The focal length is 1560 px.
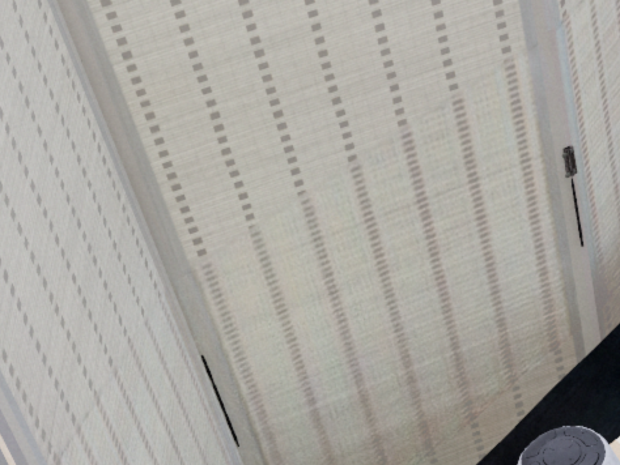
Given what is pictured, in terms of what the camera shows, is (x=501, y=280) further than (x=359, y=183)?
Yes

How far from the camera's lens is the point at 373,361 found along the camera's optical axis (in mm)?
2087

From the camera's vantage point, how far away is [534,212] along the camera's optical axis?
1.993 meters

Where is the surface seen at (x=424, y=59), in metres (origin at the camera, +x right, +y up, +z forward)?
(0.132, 0.200, 1.804)

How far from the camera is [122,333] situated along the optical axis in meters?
1.699

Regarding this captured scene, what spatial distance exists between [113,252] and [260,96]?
24.9cm

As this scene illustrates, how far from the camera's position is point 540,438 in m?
1.264

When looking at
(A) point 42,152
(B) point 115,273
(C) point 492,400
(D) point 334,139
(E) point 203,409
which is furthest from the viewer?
(C) point 492,400

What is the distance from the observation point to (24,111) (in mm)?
1493

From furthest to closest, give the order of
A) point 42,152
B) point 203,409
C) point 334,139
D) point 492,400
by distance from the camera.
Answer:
point 492,400, point 203,409, point 334,139, point 42,152

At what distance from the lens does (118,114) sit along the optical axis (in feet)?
5.746

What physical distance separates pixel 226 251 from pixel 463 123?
32.8 centimetres

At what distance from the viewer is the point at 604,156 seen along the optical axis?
204.0 cm

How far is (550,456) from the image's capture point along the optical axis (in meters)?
1.242

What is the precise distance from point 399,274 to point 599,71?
1.190 ft

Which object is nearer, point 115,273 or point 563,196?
point 115,273

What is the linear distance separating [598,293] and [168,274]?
615 mm

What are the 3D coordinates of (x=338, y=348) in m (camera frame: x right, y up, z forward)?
(0.037, -0.153, 2.056)

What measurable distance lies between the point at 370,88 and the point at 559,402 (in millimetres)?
426

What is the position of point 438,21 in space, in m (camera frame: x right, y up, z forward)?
(0.147, 0.240, 1.776)

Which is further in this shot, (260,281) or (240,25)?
(260,281)

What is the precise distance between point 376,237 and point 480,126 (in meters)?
0.196

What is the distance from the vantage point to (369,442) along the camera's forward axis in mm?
2184
